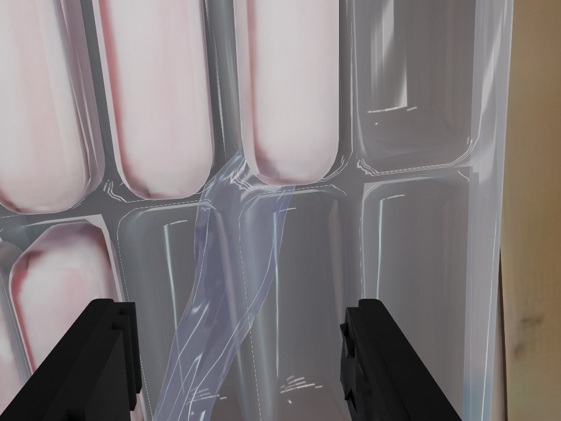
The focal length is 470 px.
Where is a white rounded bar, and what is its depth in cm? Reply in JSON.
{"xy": [142, 88], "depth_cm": 13.4}
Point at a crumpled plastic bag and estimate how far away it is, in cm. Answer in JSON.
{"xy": [190, 394], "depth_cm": 17.1}
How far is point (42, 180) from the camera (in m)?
0.14
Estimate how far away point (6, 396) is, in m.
0.17
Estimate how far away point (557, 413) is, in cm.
21.8
